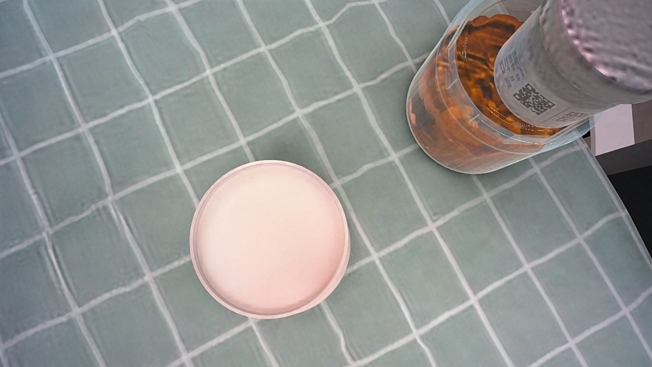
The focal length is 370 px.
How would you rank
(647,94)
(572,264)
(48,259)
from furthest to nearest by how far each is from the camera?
(572,264) → (48,259) → (647,94)

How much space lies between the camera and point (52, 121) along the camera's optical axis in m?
0.21

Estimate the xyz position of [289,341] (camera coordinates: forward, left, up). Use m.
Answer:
(0.203, 0.020, -0.088)

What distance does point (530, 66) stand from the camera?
0.14 meters

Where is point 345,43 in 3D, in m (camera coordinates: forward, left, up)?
(0.235, -0.013, 0.090)

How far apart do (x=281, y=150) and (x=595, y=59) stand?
15.4cm

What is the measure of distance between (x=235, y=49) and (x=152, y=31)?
52 mm

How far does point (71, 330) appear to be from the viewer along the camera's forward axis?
7.61 inches

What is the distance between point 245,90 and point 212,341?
5.74 inches

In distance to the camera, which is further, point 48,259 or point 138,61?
point 138,61

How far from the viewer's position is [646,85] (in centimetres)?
11.5

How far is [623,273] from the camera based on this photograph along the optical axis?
22.1 cm

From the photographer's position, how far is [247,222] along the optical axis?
12.4 cm

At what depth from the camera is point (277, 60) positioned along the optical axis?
0.753 ft

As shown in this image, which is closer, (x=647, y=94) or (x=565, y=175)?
(x=647, y=94)

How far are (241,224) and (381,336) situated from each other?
125 millimetres

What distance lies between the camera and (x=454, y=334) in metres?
0.21
